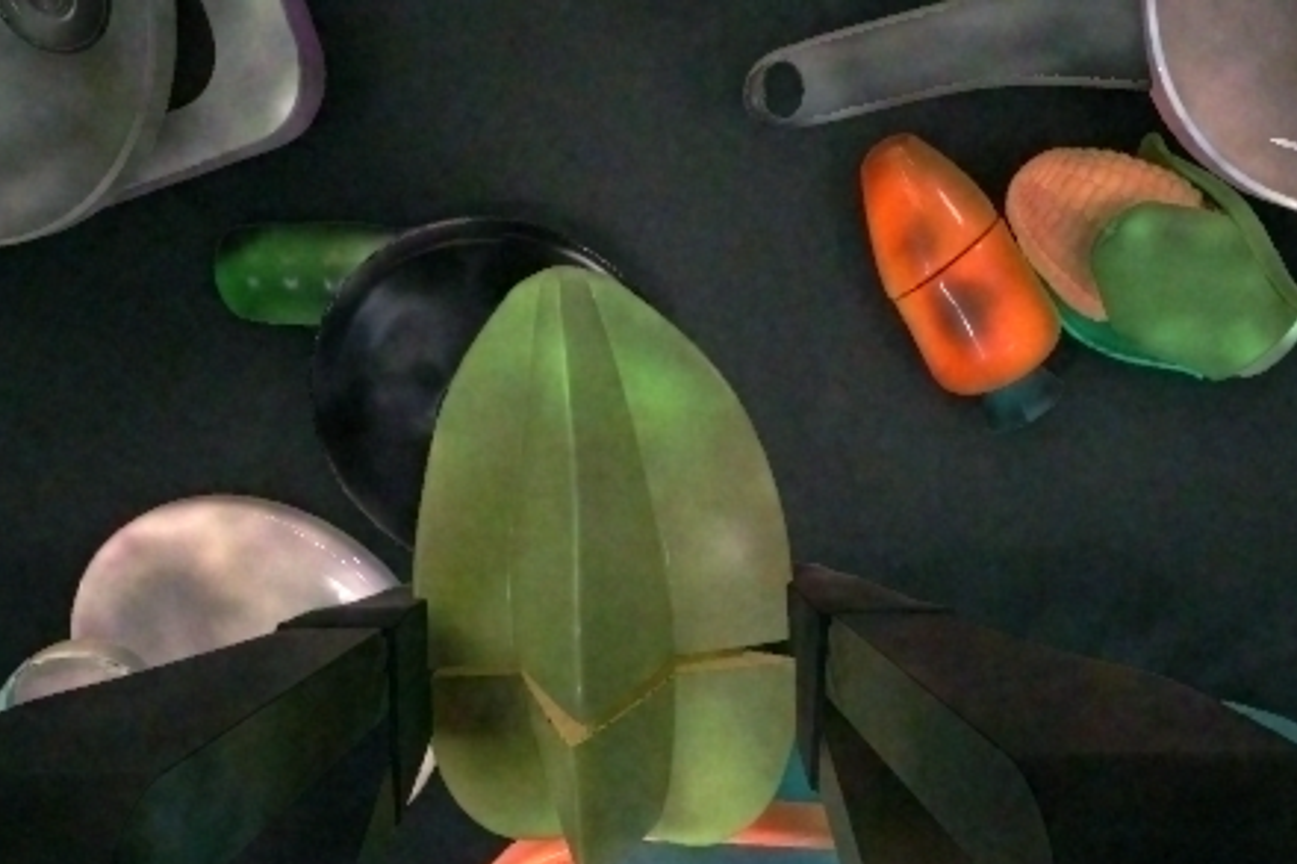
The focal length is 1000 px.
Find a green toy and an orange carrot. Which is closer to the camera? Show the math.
Green toy: pixel (546, 588), depth ≈ 11.0 cm
Orange carrot: pixel (983, 302), depth ≈ 24.5 cm
Comparison: 11.0 < 24.5
Answer: green toy
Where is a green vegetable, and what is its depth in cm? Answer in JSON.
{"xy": [257, 266], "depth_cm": 29.2}
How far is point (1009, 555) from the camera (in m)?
0.303
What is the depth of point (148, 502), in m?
0.340
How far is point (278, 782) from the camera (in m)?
0.084
